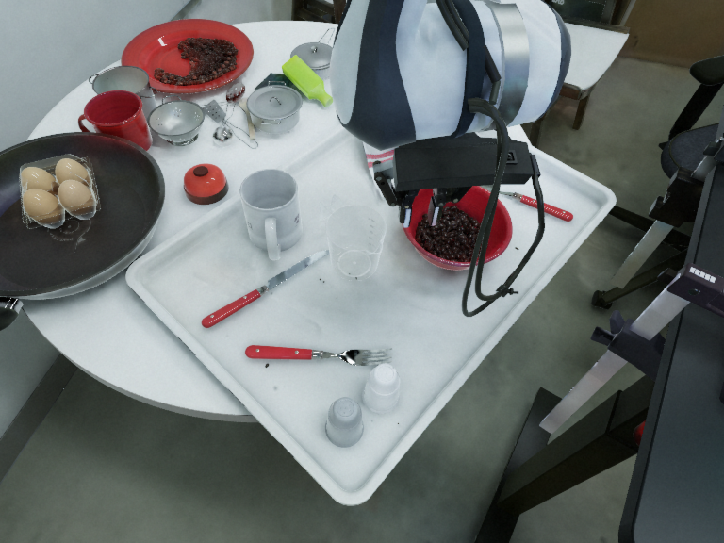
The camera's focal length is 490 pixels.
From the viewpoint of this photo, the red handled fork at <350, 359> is 63.4 cm away.
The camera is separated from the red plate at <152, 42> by 101.2 cm.
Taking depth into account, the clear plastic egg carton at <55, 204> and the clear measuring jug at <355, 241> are 43.5 cm apart.
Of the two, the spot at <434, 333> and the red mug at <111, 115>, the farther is the red mug at <111, 115>.
